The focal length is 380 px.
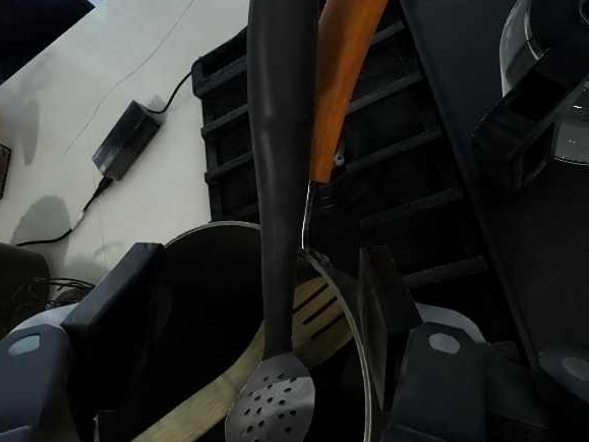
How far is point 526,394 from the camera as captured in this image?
0.060m

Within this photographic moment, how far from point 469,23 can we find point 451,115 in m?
0.087

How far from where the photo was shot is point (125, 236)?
21.24 inches

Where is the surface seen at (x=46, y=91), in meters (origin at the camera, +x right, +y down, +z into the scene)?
(-0.500, -0.262, 0.783)

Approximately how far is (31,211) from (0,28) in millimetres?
677

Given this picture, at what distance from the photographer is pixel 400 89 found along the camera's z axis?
1.134 ft

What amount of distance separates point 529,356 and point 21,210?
804 millimetres

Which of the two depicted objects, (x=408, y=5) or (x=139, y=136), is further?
(x=139, y=136)

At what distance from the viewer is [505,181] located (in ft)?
0.753

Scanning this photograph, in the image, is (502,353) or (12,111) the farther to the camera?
(12,111)

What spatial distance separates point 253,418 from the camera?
0.907ft

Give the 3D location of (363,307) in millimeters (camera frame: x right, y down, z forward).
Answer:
(18, 22, 96)

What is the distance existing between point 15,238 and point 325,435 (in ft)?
2.180

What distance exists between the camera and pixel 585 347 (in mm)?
61

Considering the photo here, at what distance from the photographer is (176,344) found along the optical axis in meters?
0.310

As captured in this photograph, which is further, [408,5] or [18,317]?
[18,317]

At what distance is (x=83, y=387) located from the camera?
74 millimetres
